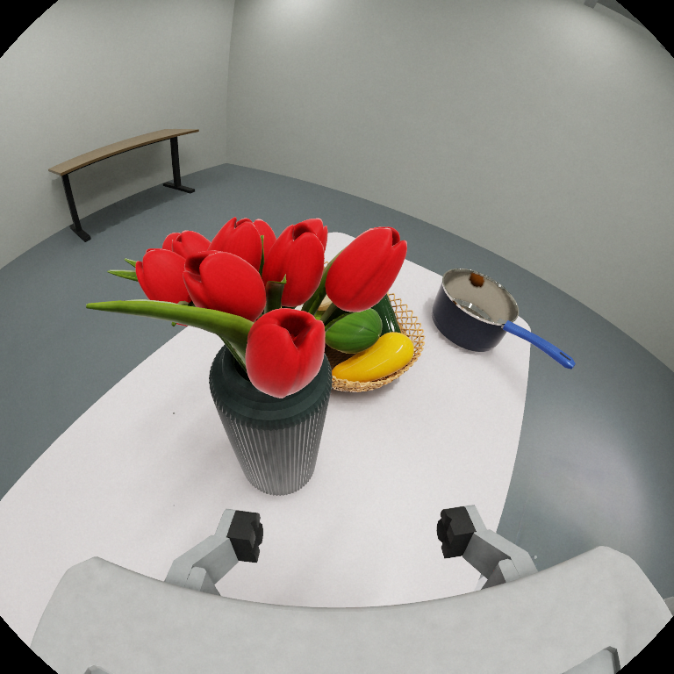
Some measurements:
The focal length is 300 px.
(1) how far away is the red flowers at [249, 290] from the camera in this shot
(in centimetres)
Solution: It's 12.6 centimetres away.
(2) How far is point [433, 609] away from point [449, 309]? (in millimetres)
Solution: I'd say 508 millimetres.
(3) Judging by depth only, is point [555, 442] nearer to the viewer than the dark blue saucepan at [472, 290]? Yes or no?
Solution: no
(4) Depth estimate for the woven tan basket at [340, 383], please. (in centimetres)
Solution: Its depth is about 39.7 centimetres.
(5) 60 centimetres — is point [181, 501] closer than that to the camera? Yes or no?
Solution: yes
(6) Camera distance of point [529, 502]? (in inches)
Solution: Its depth is about 40.1 inches.
